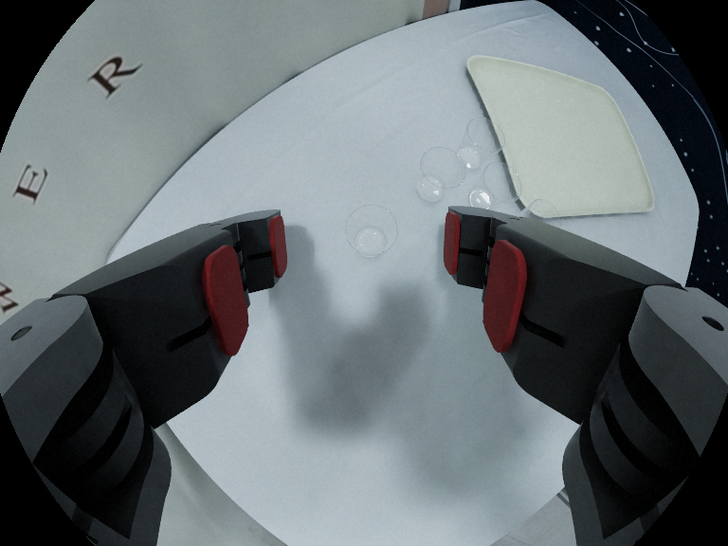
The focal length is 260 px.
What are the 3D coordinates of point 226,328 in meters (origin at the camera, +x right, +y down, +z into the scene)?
(-0.042, 0.017, 0.072)

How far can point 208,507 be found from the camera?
173 millimetres

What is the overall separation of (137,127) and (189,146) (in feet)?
0.212

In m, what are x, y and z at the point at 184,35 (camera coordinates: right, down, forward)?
(-0.136, -0.180, 0.107)

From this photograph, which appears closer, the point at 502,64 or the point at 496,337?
the point at 496,337

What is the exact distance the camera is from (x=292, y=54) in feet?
0.636

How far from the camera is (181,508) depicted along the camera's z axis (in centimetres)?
14.6

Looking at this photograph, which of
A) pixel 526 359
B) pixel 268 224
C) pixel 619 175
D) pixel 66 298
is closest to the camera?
pixel 66 298

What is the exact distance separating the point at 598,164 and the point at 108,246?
58.2 cm

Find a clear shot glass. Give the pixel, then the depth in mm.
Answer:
(370, 229), 199 mm

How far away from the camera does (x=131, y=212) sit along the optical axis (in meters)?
0.206

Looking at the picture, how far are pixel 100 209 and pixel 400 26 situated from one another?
40.7 centimetres

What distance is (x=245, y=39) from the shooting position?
0.484 feet

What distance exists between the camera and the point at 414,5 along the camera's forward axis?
0.205 meters

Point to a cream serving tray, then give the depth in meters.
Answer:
(573, 152), 0.212 meters

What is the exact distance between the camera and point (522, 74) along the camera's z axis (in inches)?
8.65

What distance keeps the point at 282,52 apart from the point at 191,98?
0.321ft

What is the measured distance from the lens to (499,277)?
7.8 centimetres

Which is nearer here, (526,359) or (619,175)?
(526,359)
